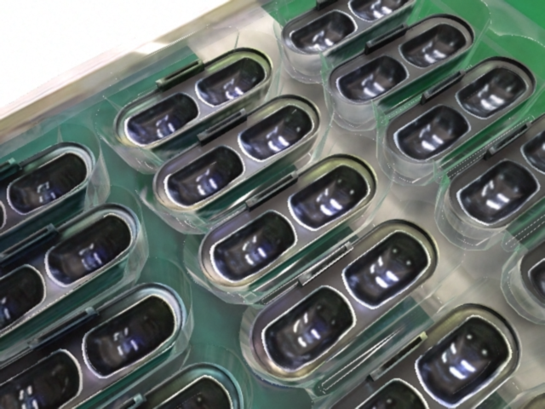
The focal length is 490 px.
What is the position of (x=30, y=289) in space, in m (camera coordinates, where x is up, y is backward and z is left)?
(-0.027, -0.158, 0.078)

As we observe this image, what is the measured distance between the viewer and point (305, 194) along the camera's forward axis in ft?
0.552

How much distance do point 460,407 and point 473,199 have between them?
0.226 ft

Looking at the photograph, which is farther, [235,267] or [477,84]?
[477,84]

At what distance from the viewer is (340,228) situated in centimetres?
16.3

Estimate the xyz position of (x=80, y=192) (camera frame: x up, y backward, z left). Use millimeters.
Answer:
(4, -170, 67)

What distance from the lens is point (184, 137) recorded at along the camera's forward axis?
18.2 cm

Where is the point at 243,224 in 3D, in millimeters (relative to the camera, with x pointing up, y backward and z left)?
(-7, -161, 10)

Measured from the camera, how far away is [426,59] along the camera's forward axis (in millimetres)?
200

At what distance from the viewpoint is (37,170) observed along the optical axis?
17.5 centimetres

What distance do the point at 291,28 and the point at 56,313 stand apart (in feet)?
0.459

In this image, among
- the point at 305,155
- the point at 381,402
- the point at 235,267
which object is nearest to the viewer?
the point at 381,402

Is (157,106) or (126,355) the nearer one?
(126,355)

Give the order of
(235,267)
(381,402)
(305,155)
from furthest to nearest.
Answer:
(305,155), (235,267), (381,402)

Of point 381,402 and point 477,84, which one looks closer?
point 381,402

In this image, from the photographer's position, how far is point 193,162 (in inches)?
6.80

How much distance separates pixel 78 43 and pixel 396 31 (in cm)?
13.4

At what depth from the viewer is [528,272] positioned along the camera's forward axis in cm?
15.0

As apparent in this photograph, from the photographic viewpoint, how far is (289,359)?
144 millimetres

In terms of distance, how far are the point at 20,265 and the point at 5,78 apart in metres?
0.090

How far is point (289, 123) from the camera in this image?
185mm

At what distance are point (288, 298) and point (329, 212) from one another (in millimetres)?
36

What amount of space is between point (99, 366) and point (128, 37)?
0.138 meters
